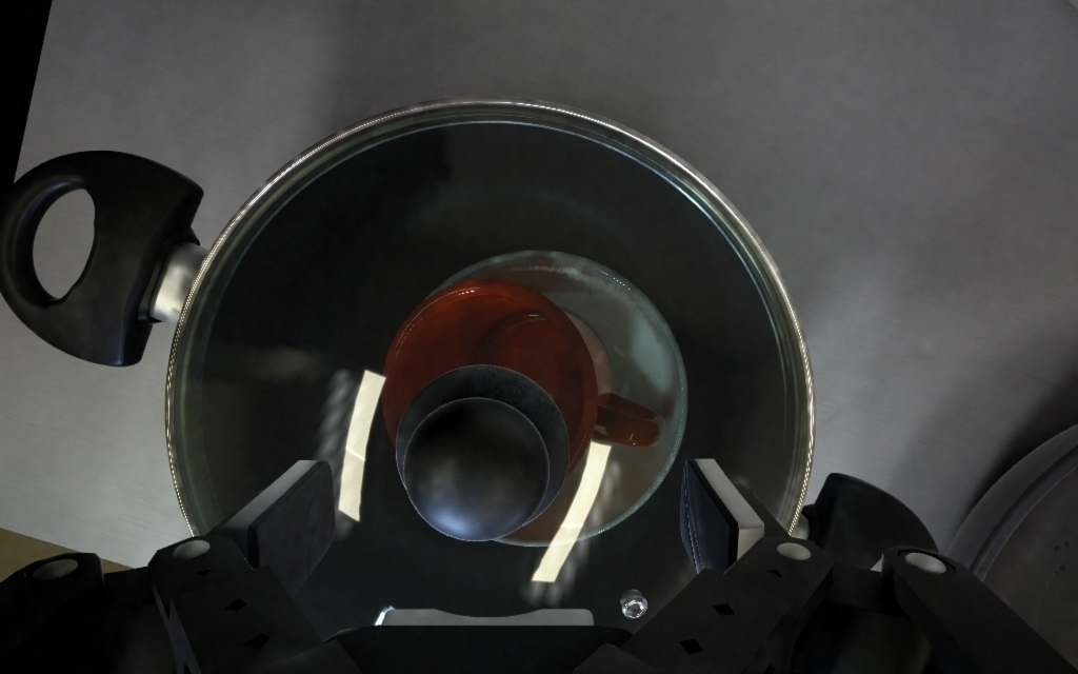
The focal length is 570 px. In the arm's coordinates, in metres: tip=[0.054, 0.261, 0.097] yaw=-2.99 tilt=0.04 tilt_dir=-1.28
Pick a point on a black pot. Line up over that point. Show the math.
Black pot: at (120, 289)
Spot straight below the gripper: (514, 455)
Error right in the image ≈ -0.149 m
Error up in the image ≈ 0.048 m
Image right, in the arm's axes = (cos(yaw), sin(yaw)) = (cos(-2.99), sin(-2.99)) = (-0.989, -0.151)
Image up, in the arm's axes = (-sin(yaw), cos(yaw)) = (0.151, -0.989)
Move = error right × image right + error up × image up = -0.149 × (-0.989, -0.151) + 0.048 × (0.151, -0.989) = (0.155, -0.025) m
Target = tip + move = (0.054, 0.261) + (0.155, -0.025) = (0.209, 0.236) m
Distance to move = √(0.155² + (-0.025)²) = 0.157 m
Lined up before the move (within 0.02 m)? 0.157 ≥ 0.02, so no
